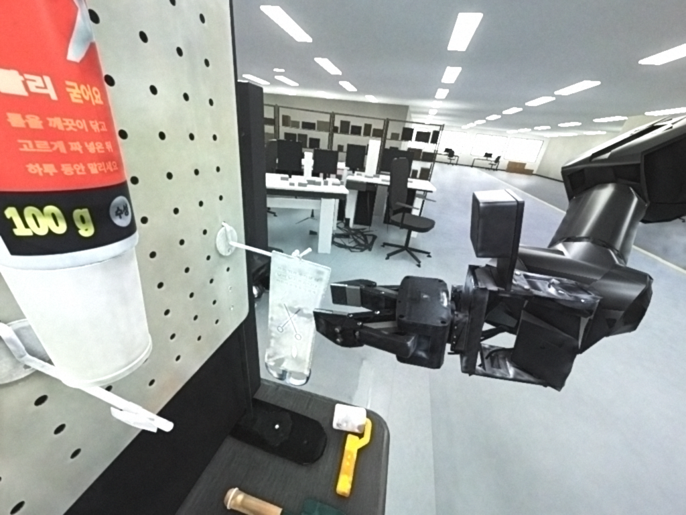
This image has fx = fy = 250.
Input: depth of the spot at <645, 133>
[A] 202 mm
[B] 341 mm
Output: B
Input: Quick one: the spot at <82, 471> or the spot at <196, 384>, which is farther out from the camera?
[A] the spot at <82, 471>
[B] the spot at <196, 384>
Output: B
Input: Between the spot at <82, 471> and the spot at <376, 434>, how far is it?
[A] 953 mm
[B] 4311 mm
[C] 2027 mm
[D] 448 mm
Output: D
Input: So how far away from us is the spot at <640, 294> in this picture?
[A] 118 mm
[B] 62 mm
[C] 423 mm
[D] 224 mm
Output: D
